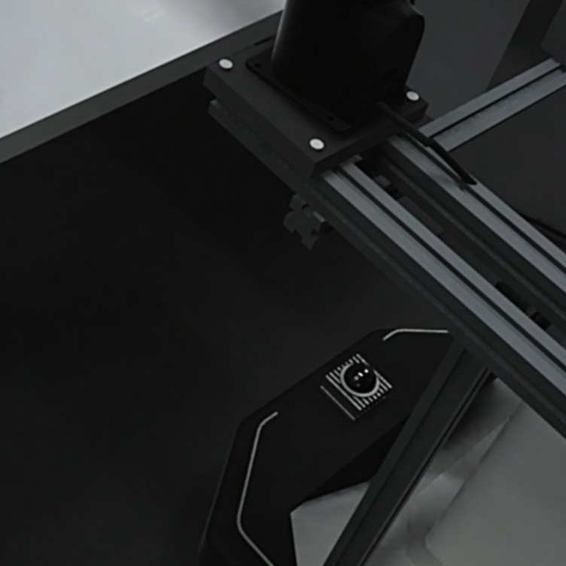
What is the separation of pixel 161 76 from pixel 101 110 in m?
0.059

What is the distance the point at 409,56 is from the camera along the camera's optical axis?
2.559 ft

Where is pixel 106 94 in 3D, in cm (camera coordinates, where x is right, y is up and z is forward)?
(-12.8, 13.7, 81.3)

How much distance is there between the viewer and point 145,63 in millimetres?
837

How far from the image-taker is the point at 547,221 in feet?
2.698

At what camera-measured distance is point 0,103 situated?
2.539 feet

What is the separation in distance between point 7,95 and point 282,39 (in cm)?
19.6

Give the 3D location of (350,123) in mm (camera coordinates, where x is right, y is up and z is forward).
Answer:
(47, 110, 779)

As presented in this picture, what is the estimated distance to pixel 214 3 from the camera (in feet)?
2.972

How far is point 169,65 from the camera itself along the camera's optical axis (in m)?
0.851

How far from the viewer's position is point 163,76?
85.4 centimetres

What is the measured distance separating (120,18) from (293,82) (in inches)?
6.54

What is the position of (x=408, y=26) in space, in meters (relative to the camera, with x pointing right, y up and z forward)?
(0.083, 0.171, 0.747)

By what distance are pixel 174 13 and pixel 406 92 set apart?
201 mm

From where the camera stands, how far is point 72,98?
2.606 ft

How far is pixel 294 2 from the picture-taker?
2.476 feet
